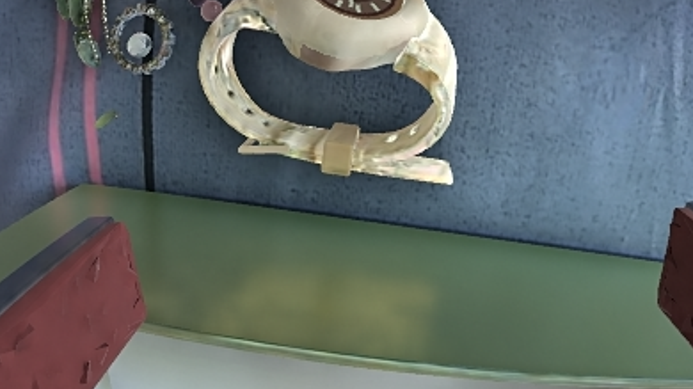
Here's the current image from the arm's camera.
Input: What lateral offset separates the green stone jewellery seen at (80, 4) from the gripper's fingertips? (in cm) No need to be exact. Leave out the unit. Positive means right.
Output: -10
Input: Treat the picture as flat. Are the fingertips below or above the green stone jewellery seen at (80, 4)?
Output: below
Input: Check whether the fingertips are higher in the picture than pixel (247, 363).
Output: yes
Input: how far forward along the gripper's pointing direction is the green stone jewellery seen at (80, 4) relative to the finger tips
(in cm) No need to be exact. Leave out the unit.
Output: 8
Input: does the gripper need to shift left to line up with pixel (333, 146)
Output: yes
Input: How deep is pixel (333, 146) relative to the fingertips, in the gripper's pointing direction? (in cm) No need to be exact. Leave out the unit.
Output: 7
